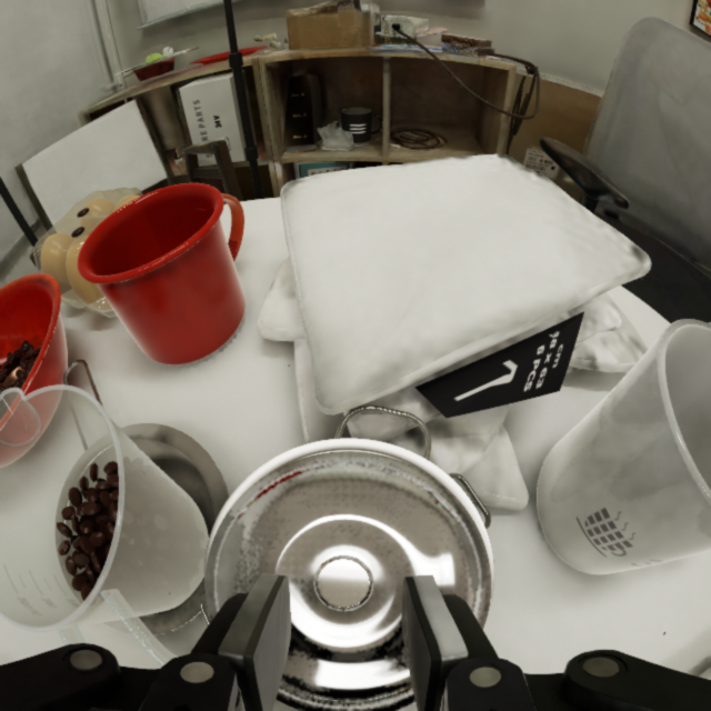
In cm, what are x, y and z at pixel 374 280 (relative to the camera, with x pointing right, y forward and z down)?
(0.9, 15.6, -3.4)

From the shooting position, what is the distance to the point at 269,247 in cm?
27.1

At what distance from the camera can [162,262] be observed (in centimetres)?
14.0

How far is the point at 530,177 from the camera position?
0.189 metres

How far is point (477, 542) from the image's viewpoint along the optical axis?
0.104 m

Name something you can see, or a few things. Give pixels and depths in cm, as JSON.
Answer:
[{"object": "red mug", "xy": [172, 309], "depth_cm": 16.6}, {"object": "round metal container", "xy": [403, 453], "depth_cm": 12.7}]

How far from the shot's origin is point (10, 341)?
7.76 inches

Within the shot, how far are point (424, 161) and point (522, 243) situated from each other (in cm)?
9.7

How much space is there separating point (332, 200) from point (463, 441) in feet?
0.480

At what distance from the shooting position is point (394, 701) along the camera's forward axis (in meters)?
0.072

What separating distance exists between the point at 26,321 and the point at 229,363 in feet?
0.638

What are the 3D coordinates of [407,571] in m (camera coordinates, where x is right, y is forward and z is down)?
(0.016, 0.094, 0.066)

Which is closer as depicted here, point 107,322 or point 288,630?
point 288,630

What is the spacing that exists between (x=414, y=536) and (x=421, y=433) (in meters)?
0.055

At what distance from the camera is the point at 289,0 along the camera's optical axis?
748 millimetres

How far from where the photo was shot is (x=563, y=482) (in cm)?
12.6

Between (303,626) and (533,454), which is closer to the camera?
(303,626)

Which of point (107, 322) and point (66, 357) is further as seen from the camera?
point (107, 322)
